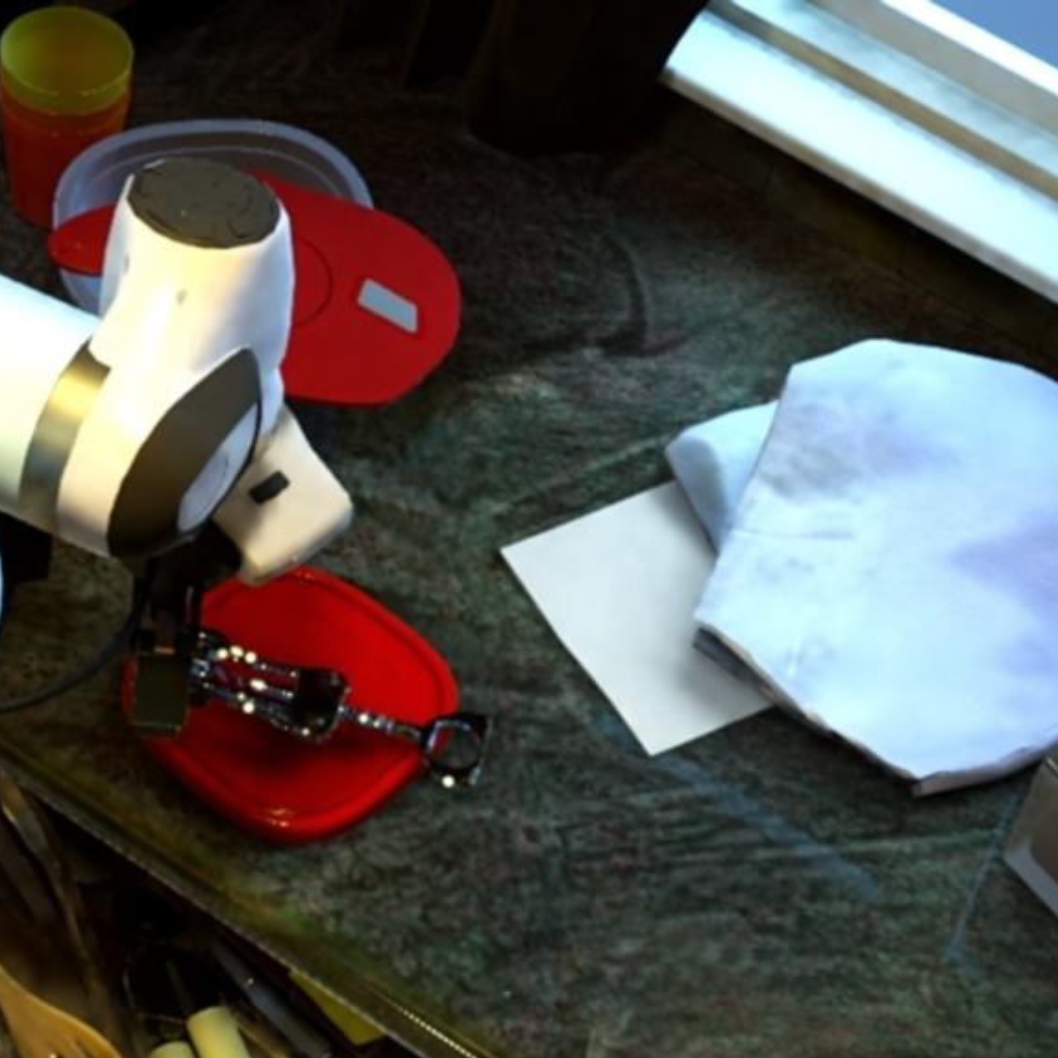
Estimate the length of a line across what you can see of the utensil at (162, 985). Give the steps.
True span ~ 4.7 cm
Edge pixels: (129, 1000), (201, 968)
Span in pixels = sqrt((201 - 129)**2 + (1000 - 968)**2) = 79 px
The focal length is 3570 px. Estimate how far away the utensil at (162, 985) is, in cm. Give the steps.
Depth = focal length * true span / span in pixels = 3570 * 4.7 / 79 = 212.4 cm
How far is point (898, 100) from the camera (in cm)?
216.5
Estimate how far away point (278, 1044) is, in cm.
198.4
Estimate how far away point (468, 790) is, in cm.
190.3
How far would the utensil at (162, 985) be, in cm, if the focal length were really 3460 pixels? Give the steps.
Depth = focal length * true span / span in pixels = 3460 * 4.7 / 79 = 205.8 cm
